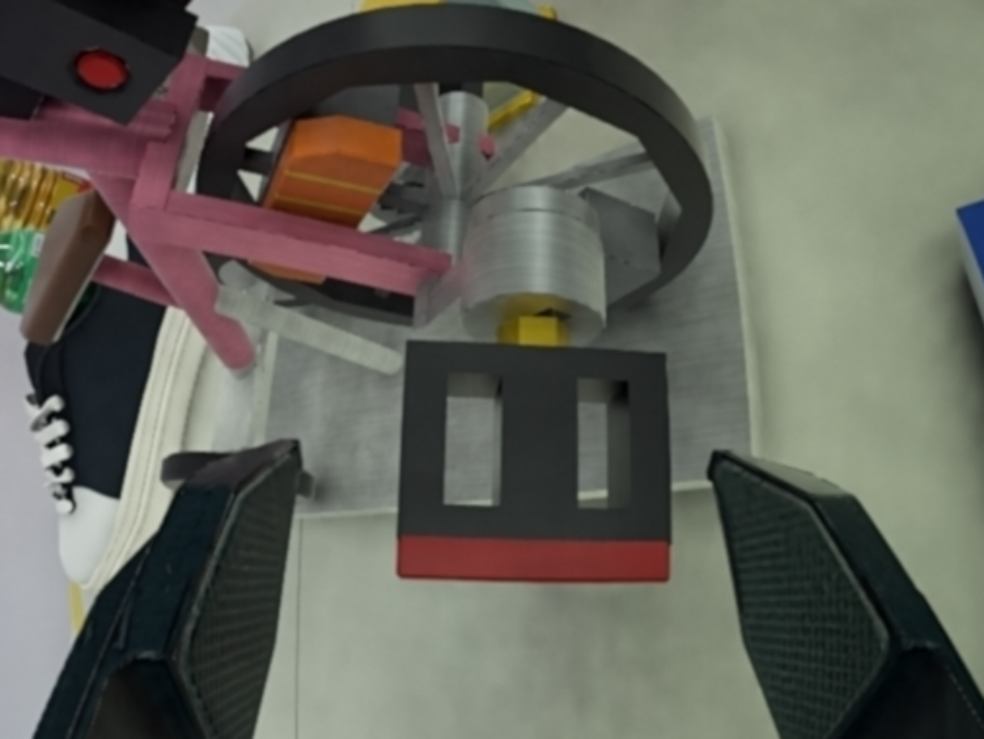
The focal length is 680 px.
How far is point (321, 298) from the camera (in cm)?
21.0
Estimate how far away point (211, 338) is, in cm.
24.4
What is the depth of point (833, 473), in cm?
16.8
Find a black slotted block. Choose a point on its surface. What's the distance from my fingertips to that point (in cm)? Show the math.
Where the fingertips would meet: pixel (512, 456), depth ≈ 10.7 cm
Black slotted block: pixel (474, 537), depth ≈ 10.8 cm
Ahead = object depth − fingertip depth = 10.8 − 10.7 = 0.1 cm
Right of the fingertips ≈ -0.6 cm
Down from the fingertips ≈ 1.3 cm
Distance = √(ahead² + right² + down²) = √(0.1² + (-0.6)² + 1.3²) = 1.4 cm
